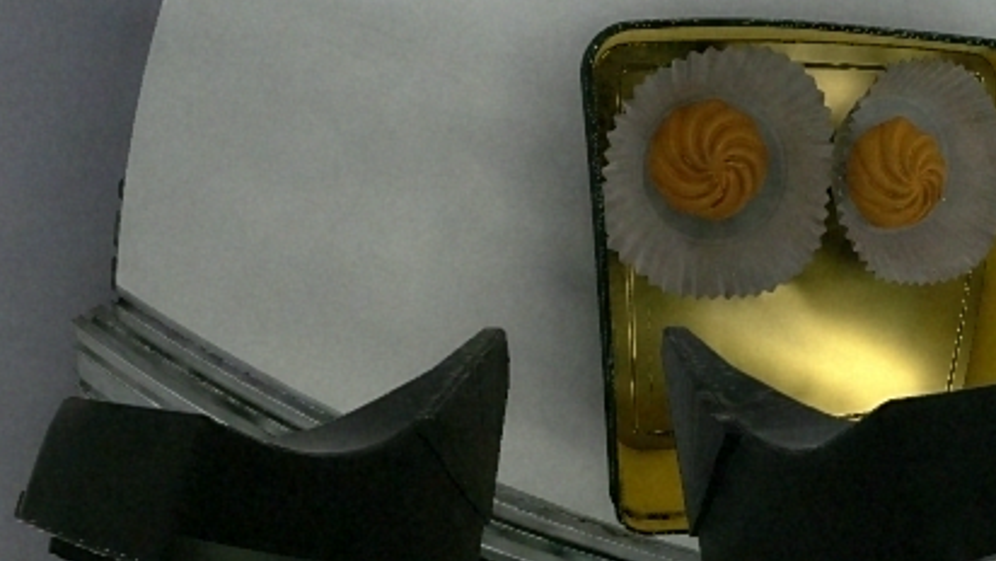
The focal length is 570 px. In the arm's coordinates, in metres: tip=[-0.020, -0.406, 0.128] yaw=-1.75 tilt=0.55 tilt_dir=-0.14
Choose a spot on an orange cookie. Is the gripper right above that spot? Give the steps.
Orange cookie: at (888, 194)
Spot straight below the gripper: (592, 249)
Error right in the picture ≈ 0.110 m
Error up in the picture ≈ 0.023 m
Picture right, in the arm's axes = (cos(yaw), sin(yaw)) = (cos(-1.75), sin(-1.75)) = (-0.178, -0.984)
Picture up, in the arm's axes = (-sin(yaw), cos(yaw)) = (0.984, -0.178)
Move = error right × picture right + error up × picture up = 0.110 × (-0.178, -0.984) + 0.023 × (0.984, -0.178) = (0.003, -0.112) m
New position = tip + move = (-0.020, -0.406) + (0.003, -0.112) = (-0.017, -0.518) m
Length of the move = √(0.003² + (-0.112)²) = 0.112 m
Lined up (within 0.02 m)? 0.112 ≥ 0.02, so no
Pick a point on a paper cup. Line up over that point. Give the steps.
Paper cup: at (934, 85)
Spot straight below the gripper: (592, 249)
Error right in the picture ≈ 0.132 m
Error up in the picture ≈ 0.064 m
Picture right, in the arm's axes = (cos(yaw), sin(yaw)) = (cos(-1.75), sin(-1.75)) = (-0.178, -0.984)
Picture up, in the arm's axes = (-sin(yaw), cos(yaw)) = (0.984, -0.178)
Move = error right × picture right + error up × picture up = 0.132 × (-0.178, -0.984) + 0.064 × (0.984, -0.178) = (0.039, -0.141) m
New position = tip + move = (-0.020, -0.406) + (0.039, -0.141) = (0.019, -0.547) m
Length of the move = √(0.039² + (-0.141)²) = 0.146 m
Lined up already (within 0.02 m)? 0.146 ≥ 0.02, so no
